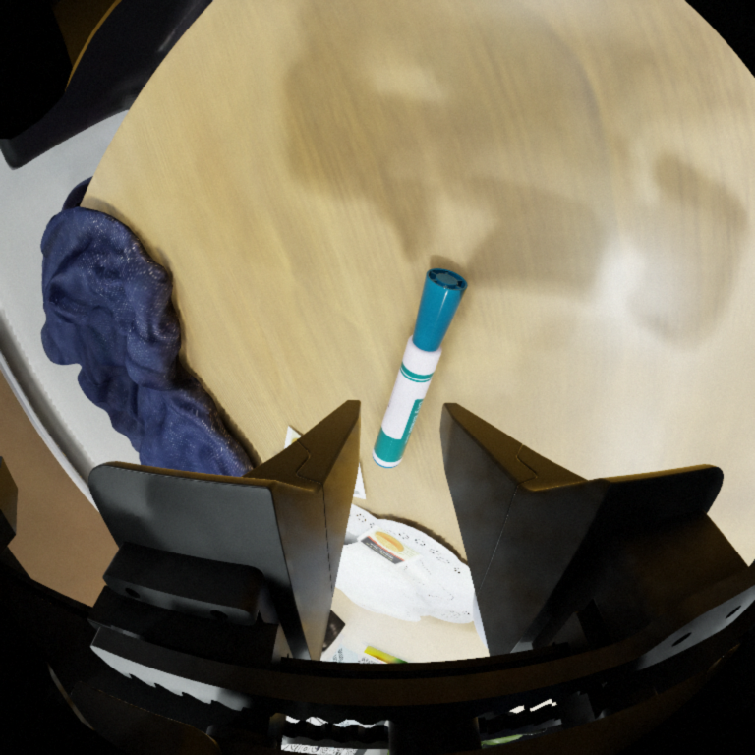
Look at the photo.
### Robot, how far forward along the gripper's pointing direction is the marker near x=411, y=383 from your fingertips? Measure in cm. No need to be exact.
6 centimetres

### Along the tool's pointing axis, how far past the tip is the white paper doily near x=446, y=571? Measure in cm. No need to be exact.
11 centimetres

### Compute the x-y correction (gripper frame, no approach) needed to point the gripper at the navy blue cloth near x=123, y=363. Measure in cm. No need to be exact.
left: 31 centimetres, down: 7 centimetres

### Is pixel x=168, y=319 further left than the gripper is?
yes

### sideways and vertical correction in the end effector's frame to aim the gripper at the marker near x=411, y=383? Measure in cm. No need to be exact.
right: 1 centimetre and down: 2 centimetres

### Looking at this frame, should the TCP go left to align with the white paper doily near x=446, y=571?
no

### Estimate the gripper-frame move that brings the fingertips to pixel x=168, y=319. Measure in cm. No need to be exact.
left: 19 centimetres, down: 1 centimetre, forward: 18 centimetres

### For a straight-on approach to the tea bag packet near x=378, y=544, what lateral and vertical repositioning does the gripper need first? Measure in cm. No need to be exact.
left: 1 centimetre and down: 23 centimetres

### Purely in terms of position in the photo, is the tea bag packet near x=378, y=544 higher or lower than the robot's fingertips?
lower

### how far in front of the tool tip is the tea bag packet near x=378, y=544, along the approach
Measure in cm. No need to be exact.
14 centimetres

